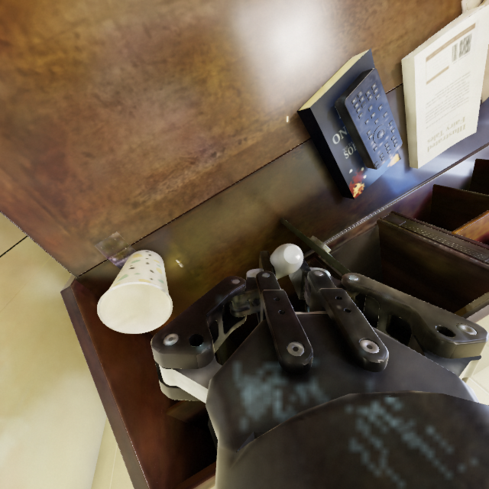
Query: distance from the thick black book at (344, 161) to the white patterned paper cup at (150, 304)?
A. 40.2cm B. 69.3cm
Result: A
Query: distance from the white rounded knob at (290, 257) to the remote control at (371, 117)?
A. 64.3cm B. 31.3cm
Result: B
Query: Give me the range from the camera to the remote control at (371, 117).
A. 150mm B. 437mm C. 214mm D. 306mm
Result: D
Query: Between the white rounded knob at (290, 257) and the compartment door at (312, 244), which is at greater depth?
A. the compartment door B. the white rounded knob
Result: A
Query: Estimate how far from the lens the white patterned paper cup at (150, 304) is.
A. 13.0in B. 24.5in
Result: A
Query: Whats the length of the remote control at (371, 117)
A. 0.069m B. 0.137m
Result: B
